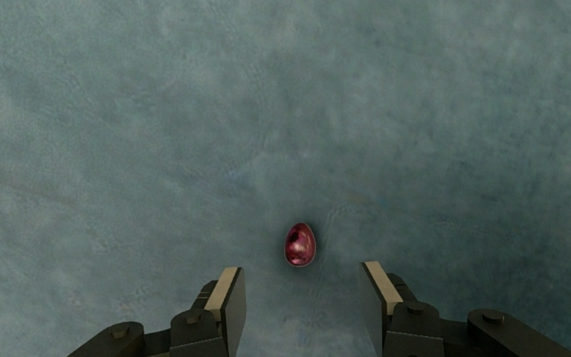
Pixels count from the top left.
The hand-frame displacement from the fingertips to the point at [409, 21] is 5.5 centimetres right, 11.6 centimetres up and 6.2 centimetres forward.
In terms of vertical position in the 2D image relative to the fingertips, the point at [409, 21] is further up.
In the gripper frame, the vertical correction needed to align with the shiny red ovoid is 0.6 centimetres up.
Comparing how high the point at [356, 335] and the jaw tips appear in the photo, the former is lower.
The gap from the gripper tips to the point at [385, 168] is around 8.7 centimetres.
